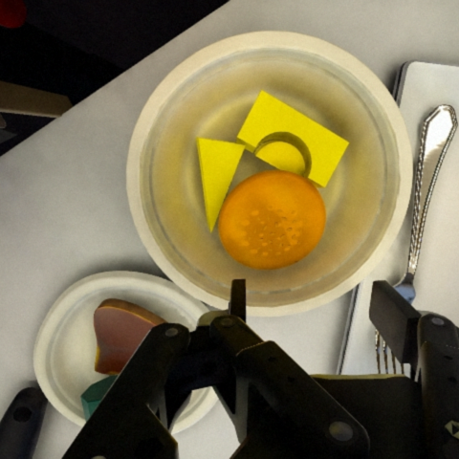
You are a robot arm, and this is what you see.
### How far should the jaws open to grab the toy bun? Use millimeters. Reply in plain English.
Roughly 67 millimetres.

